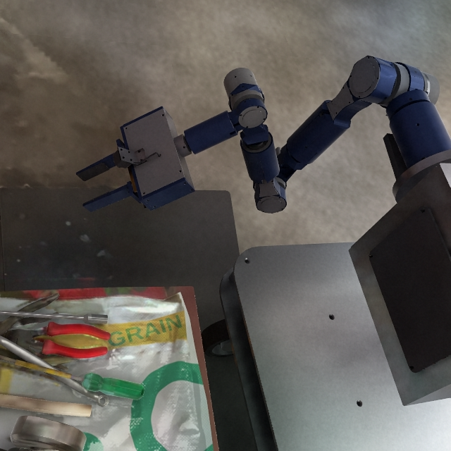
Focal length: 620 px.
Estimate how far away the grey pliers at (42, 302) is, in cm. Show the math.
True size ≈ 7.2 cm
Edges: (23, 311), (59, 295)
Size in the image = sqrt((59 - 23)^2 + (311 - 295)^2) = 39 px
Depth = focal length * true size / size in the image = 620 * 7.2 / 39 = 114.5 cm
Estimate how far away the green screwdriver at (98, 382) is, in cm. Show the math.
True size ≈ 21.9 cm
Edges: (15, 364), (143, 393)
Size in the image = sqrt((143 - 15)^2 + (393 - 364)^2) = 131 px
Depth = focal length * true size / size in the image = 620 * 21.9 / 131 = 103.6 cm
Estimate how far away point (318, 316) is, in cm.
125.7
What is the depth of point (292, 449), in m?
1.096
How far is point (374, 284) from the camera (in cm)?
103.8
